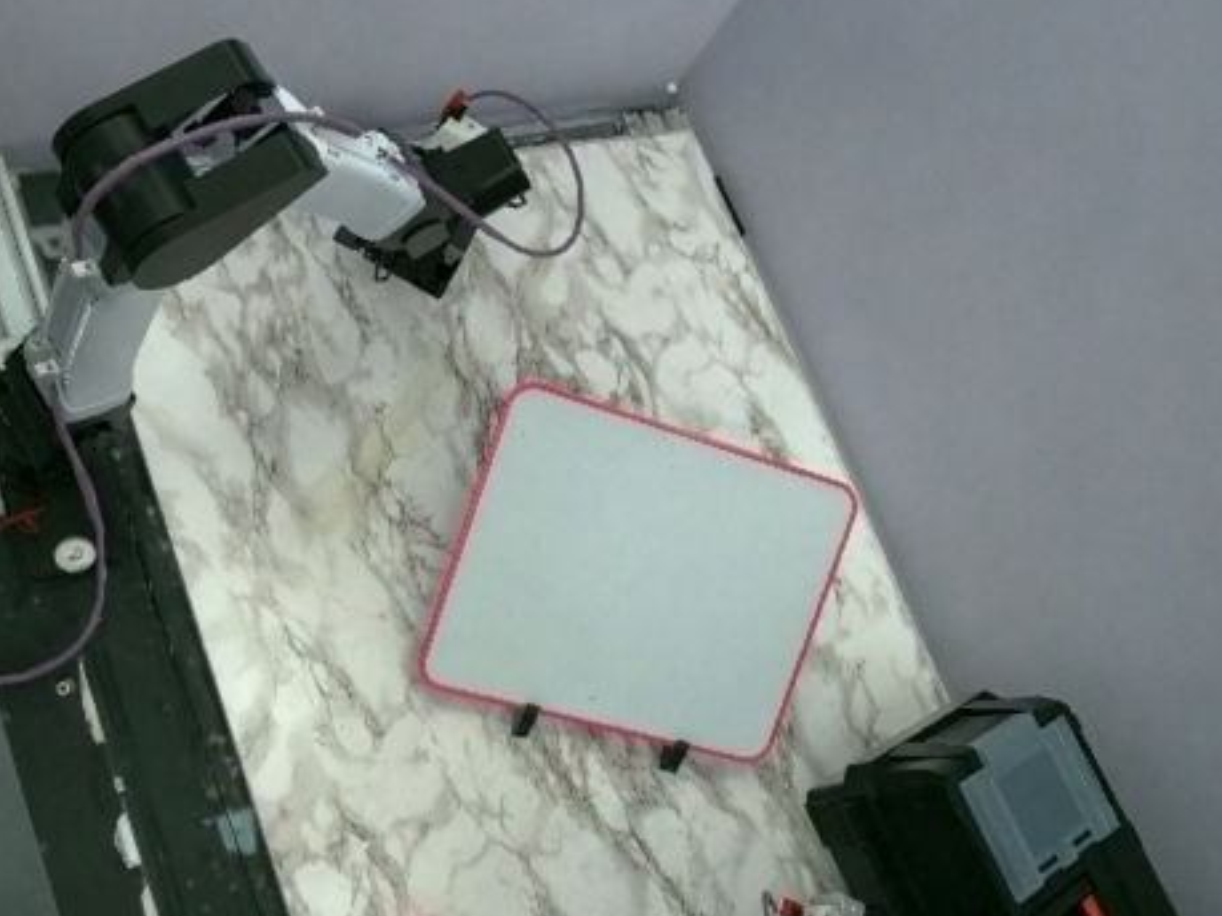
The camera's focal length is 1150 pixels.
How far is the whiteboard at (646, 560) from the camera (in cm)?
103.5
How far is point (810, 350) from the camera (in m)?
1.30
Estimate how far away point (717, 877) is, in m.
1.06
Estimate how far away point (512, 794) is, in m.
1.01
